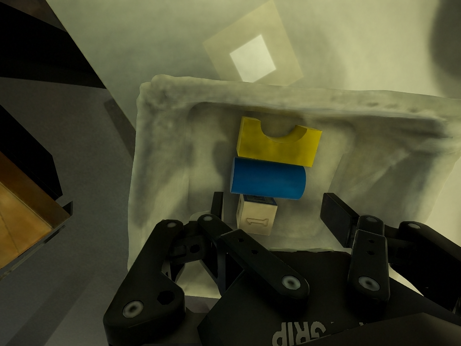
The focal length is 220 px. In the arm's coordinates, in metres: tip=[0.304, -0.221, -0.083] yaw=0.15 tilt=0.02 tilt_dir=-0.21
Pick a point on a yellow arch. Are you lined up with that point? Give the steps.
Yellow arch: at (303, 144)
Going straight down, the gripper lands at: (267, 194)
Gap right in the image ≈ 0.024 m
Gap up in the image ≈ 0.043 m
Image right, in the arm's axes = (cos(yaw), sin(yaw)) = (cos(0.15), sin(0.15)) = (0.989, 0.149)
Image up, in the arm's axes = (-sin(yaw), cos(yaw)) = (-0.149, 0.989)
Move = gap right × image right + gap up × image up = 0.024 × (0.989, 0.149) + 0.043 × (-0.149, 0.989) = (0.017, 0.046) m
Goal = tip + move = (0.304, -0.221) + (0.017, 0.046) = (0.321, -0.175) m
Length of the move = √(0.017² + 0.046²) = 0.049 m
Lined up (within 0.02 m)? 0.049 ≥ 0.02, so no
